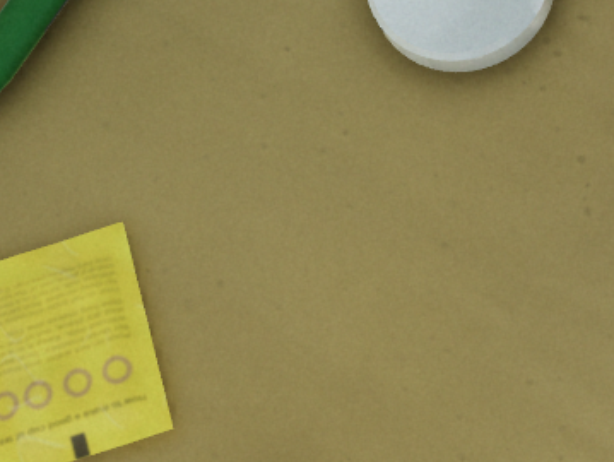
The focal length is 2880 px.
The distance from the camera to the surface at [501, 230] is 955 millimetres.
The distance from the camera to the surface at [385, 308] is 956 millimetres.
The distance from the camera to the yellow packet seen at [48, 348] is 975 millimetres.
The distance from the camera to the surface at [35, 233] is 993 millimetres.
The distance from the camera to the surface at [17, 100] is 1010 millimetres.
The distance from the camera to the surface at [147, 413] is 961 millimetres.
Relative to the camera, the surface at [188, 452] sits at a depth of 957 millimetres.
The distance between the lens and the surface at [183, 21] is 1004 millimetres.
